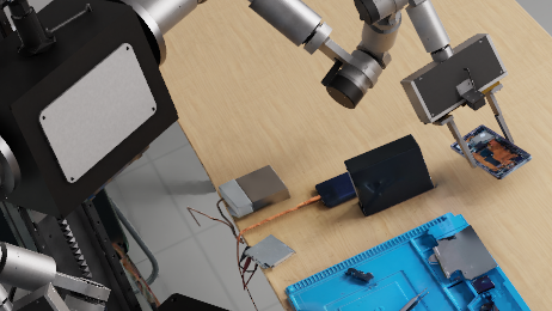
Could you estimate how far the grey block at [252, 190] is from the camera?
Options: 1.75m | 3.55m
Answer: 3.55m
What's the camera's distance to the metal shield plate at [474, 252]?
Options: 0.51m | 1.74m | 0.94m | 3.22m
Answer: 3.22m
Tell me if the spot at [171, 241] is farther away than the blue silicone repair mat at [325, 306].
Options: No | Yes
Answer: Yes
